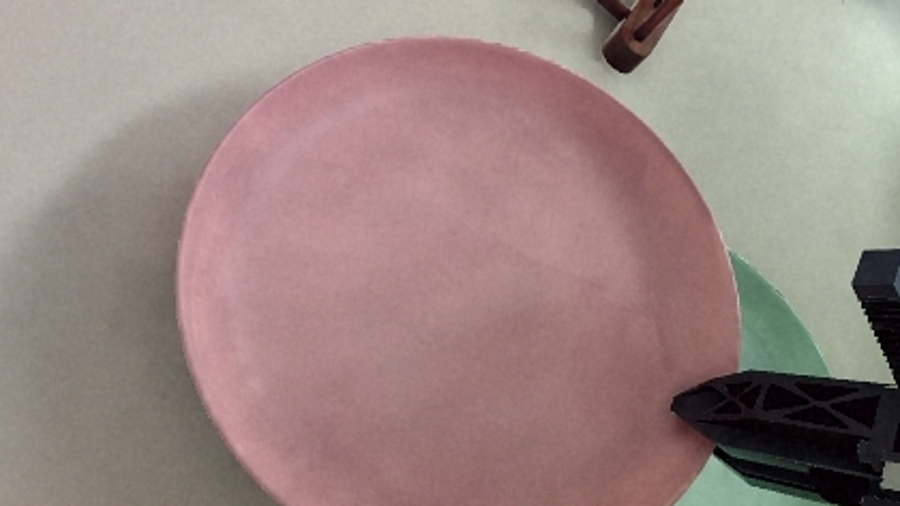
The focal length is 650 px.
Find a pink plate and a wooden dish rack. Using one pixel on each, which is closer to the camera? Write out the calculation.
Pink plate: pixel (511, 402), depth ≈ 22.3 cm
Wooden dish rack: pixel (633, 41), depth ≈ 38.4 cm
Compare the depths: 22.3 < 38.4
Answer: pink plate
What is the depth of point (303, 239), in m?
0.224
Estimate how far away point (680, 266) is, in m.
0.267
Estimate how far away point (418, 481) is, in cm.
20.0
